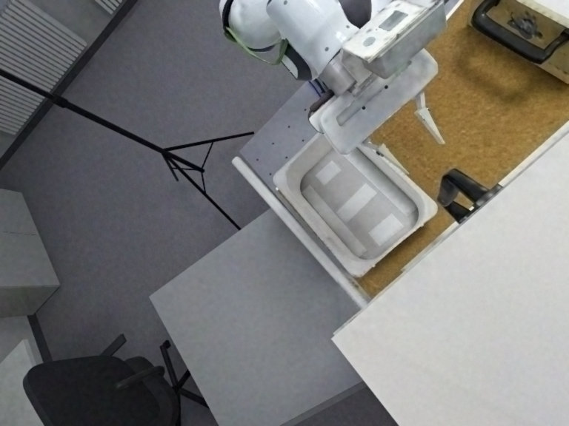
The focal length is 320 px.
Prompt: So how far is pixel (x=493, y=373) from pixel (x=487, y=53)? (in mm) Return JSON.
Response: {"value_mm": 976}

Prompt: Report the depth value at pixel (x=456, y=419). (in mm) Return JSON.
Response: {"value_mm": 316}

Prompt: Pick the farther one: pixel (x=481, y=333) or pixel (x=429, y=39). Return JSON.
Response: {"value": "pixel (x=429, y=39)"}

